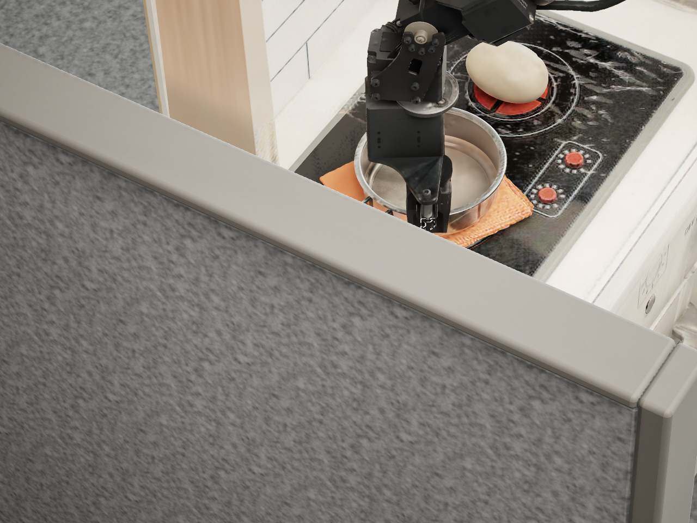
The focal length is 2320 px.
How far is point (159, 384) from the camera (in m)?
1.370
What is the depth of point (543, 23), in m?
1.637
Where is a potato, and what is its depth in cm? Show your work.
Location: (529, 78)
Edge pixels: (469, 51), (545, 89)
Span in pixels = sqrt((545 - 469)^2 + (89 - 51)^2) = 85 px
Physical span ≈ 5.8 cm
Depth = focal length * physical span / span in pixels = 2320 * 5.8 / 85 = 158.3 cm
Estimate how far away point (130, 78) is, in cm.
253.5
